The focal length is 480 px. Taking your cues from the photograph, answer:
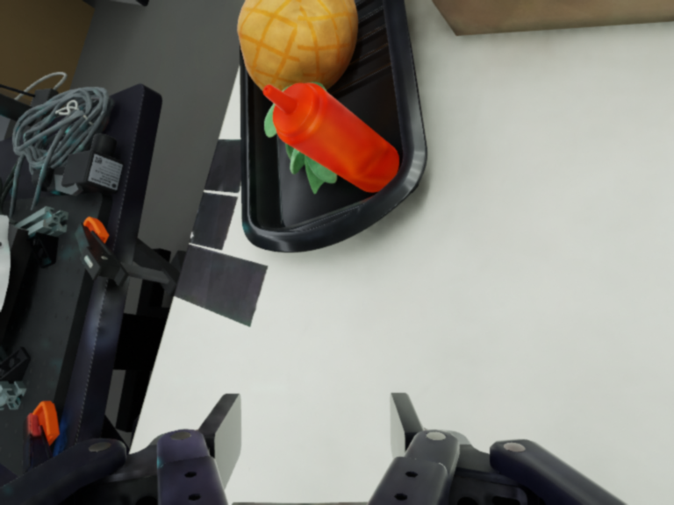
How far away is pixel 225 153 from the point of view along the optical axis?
0.442 metres

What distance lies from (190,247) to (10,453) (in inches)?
12.44

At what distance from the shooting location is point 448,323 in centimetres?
28.3

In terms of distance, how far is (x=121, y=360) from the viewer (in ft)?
2.275

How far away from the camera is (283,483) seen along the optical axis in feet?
1.067

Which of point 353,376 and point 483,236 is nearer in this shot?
point 483,236

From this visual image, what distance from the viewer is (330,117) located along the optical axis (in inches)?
10.26

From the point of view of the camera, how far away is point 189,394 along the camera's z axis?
399 mm

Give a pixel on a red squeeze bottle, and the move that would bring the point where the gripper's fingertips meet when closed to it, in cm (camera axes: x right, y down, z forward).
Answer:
(363, 153), offset (2.3, -11.9, 11.7)

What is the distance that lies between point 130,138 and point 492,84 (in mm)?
409

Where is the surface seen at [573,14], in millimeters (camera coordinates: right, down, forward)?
(130, -131, 267)

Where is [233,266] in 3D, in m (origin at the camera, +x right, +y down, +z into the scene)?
(-0.086, 0.011, 0.403)

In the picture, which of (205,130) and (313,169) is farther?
(205,130)

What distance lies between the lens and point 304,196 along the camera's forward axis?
370 mm

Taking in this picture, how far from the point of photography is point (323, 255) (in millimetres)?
349

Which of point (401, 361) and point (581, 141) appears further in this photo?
point (401, 361)

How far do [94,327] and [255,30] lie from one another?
1.135 feet

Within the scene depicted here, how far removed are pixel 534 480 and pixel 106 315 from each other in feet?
1.595
